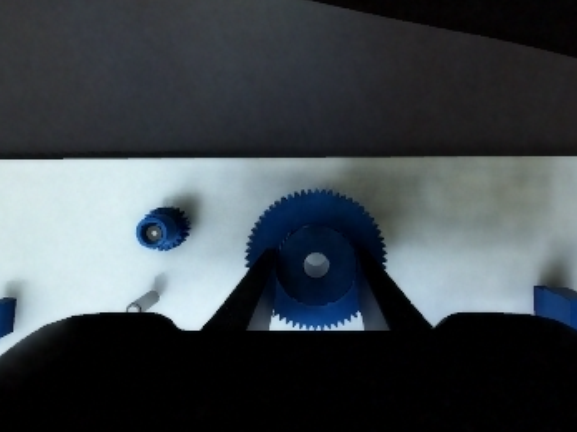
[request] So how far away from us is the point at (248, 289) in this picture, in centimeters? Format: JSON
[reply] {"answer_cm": 10.8}
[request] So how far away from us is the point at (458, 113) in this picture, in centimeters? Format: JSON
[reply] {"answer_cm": 16.6}
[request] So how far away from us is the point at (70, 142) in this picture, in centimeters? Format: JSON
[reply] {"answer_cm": 18.5}
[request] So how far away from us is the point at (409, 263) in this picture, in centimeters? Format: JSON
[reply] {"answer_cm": 17.1}
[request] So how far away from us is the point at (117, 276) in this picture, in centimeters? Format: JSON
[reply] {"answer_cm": 18.4}
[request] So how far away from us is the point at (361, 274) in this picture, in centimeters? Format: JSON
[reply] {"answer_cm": 11.6}
